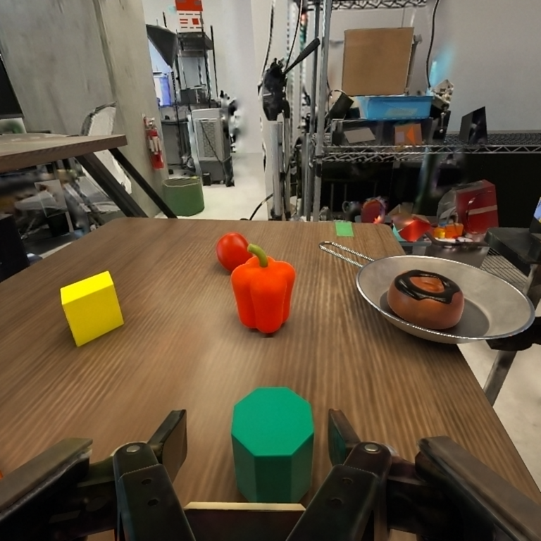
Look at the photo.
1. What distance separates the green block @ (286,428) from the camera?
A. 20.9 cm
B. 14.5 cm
B. 14.5 cm
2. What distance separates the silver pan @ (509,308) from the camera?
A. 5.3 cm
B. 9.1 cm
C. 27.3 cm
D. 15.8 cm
C. 27.3 cm
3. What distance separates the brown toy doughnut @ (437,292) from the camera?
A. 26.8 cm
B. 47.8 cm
A. 26.8 cm
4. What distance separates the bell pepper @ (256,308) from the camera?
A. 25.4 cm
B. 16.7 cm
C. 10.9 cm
A. 25.4 cm
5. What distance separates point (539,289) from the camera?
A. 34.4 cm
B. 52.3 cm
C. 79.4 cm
A. 34.4 cm
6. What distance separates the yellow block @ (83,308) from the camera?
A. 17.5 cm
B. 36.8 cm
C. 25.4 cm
C. 25.4 cm
